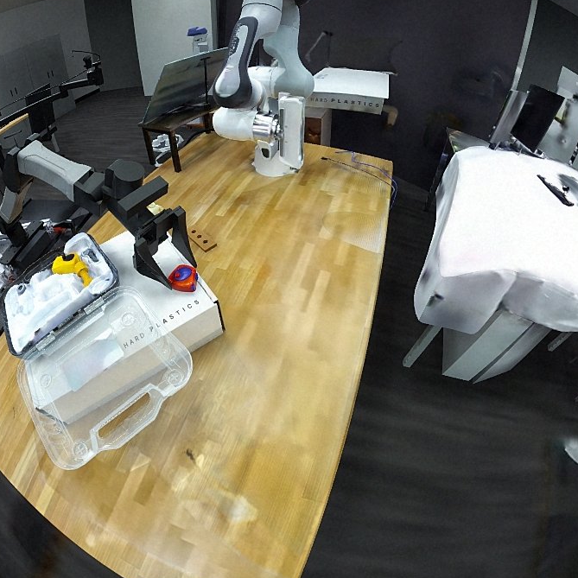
Input: does the clear tool case at (75, 395) sit closer to the lens than the dark brown stand at (177, 117) does
Output: yes
Input: quick q: point (295, 244) under 17 inches from the cam?
Output: no
Input: From where this photo was taken, how far away is point (228, 412), in inches?
Output: 21
Input: Could you estimate how far the thin rectangular panel at (186, 83) is from the camera, in inches?
Output: 37
Input: is point (130, 225) nearer to camera compared to point (229, 181)
Output: yes
Input: Is point (270, 258) in front of point (29, 428), as seen from the camera?
Output: no
Input: Has point (40, 162) got more than 40 inches of space between it and the camera?
Output: no
